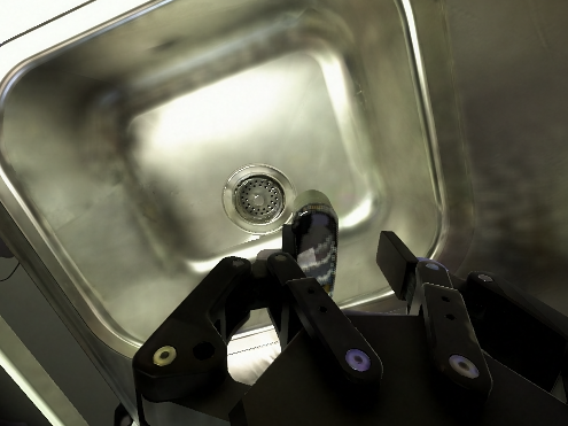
Would you mind estimating how wide the sink strainer at pixel (x=258, y=196) is? Round it. 8 cm
Find the depth of the sink strainer at pixel (x=258, y=196). Round it. 45 cm
